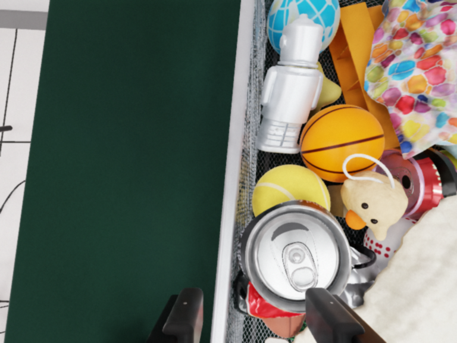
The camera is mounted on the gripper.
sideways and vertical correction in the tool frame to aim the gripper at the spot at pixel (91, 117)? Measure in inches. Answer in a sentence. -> The alignment correction needed for the spot at pixel (91, 117) in the gripper frame is 5.6 inches left and 4.8 inches up.
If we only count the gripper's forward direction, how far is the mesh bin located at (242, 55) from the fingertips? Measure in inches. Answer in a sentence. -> Moving straight along its axis, the tool tip reaches the level of the mesh bin after 1.5 inches.
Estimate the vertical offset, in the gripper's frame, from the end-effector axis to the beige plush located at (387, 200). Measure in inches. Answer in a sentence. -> To bring the jaws onto the beige plush located at (387, 200) vertically in the wrist view, the gripper should travel 1.8 inches up.
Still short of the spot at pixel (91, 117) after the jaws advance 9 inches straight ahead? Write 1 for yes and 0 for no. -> 0
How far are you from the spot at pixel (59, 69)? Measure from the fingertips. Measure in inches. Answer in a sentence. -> The spot at pixel (59, 69) is located 10.7 inches from the end effector's fingertips.
